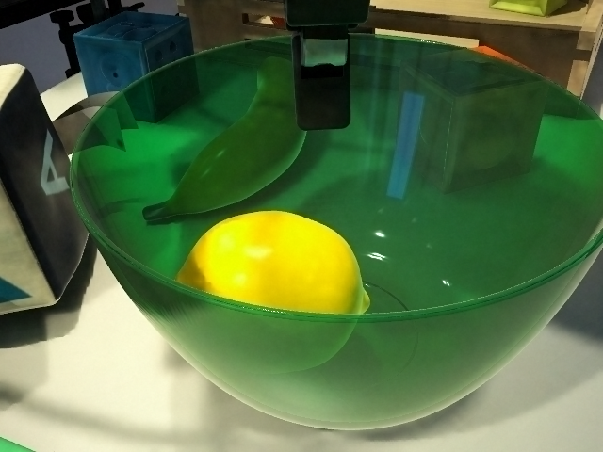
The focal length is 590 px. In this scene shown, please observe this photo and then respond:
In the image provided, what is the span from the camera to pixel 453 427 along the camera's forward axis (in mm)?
190

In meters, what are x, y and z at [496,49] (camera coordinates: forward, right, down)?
(0.366, 0.121, -0.110)

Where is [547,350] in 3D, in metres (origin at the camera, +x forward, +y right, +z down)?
(0.215, 0.090, 0.045)

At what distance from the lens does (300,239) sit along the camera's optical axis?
177 mm

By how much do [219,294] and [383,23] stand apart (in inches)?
10.97

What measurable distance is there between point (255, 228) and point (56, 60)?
6.704 ft

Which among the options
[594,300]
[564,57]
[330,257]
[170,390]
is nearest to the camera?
[330,257]

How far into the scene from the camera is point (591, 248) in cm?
12.5

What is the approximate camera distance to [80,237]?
25.5 cm

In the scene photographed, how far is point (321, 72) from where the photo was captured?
233 mm

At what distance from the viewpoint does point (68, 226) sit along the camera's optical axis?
0.808 ft

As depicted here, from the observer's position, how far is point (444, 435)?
188 millimetres

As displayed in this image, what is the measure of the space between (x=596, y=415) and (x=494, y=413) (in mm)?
33

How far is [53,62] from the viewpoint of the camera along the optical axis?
1984 mm

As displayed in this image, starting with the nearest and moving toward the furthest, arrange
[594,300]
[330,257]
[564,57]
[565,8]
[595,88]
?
[330,257] → [594,300] → [564,57] → [595,88] → [565,8]

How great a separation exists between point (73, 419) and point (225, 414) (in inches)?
2.01

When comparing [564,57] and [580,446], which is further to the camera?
[564,57]

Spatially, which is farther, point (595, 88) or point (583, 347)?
point (595, 88)

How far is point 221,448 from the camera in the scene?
0.187m

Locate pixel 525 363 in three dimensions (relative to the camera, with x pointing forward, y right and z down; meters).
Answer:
(0.210, 0.080, 0.049)

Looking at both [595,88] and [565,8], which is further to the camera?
[565,8]

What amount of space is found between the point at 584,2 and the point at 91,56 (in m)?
0.451

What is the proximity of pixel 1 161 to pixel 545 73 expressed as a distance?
306mm
